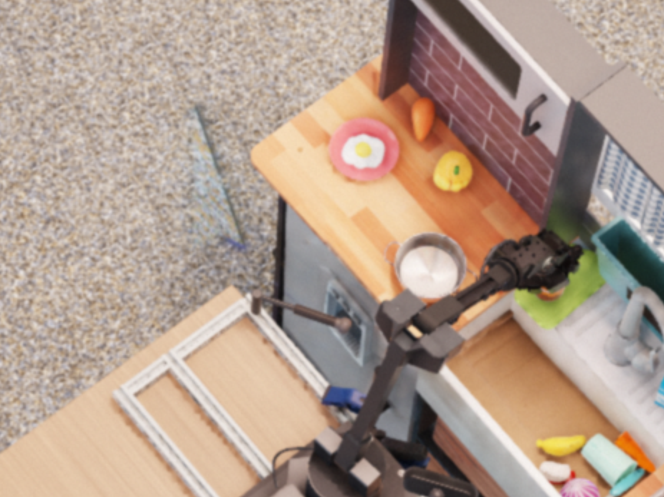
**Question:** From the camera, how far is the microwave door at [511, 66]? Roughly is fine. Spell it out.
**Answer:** Fourteen feet.

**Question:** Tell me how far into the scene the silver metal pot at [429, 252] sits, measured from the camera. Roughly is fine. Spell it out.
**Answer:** Fifteen feet.

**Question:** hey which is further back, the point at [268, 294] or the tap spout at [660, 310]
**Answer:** The point at [268, 294].

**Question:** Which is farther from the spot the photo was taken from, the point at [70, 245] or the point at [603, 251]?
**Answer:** The point at [70, 245].

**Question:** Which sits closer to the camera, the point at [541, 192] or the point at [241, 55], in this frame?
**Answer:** The point at [541, 192].

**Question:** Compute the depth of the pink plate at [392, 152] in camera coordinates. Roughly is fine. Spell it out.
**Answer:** Sixteen feet.

